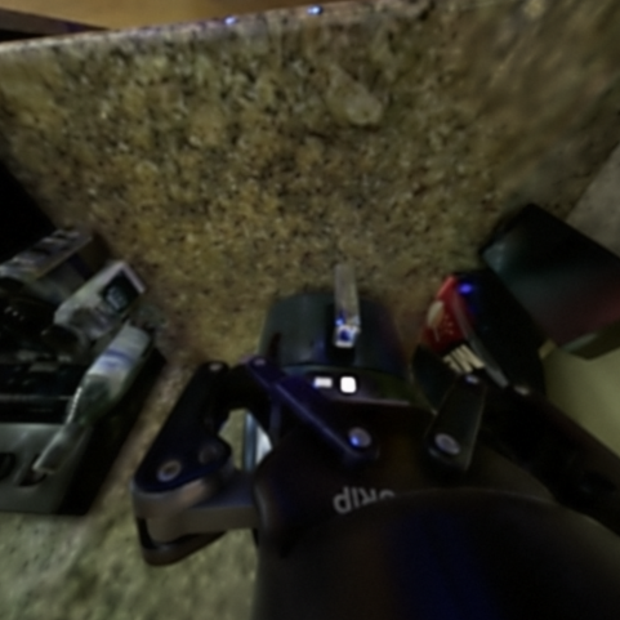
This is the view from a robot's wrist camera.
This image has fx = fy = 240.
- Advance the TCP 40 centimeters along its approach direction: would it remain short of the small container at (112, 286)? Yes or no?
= No.
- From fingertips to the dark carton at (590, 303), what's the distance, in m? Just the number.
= 0.252
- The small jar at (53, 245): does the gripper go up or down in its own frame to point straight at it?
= up
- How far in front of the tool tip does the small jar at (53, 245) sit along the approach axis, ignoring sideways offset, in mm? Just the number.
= 199
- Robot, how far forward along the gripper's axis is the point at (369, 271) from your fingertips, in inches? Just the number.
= 10.7
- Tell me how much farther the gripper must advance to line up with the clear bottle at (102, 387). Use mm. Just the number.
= 174
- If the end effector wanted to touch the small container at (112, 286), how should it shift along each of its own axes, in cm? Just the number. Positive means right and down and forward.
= [-36.3, 1.7, 24.5]
